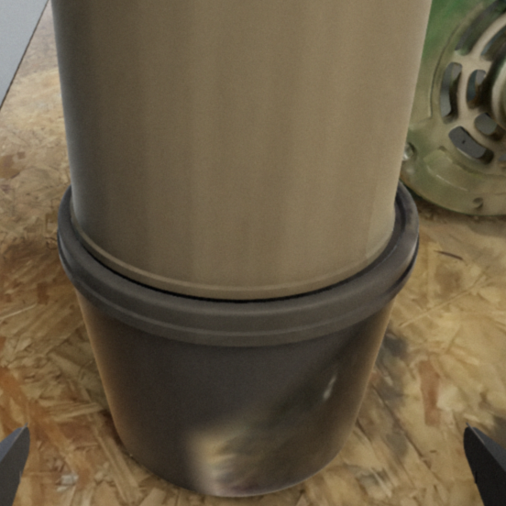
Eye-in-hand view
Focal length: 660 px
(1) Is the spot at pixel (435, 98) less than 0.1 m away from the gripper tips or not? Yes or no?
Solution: No.
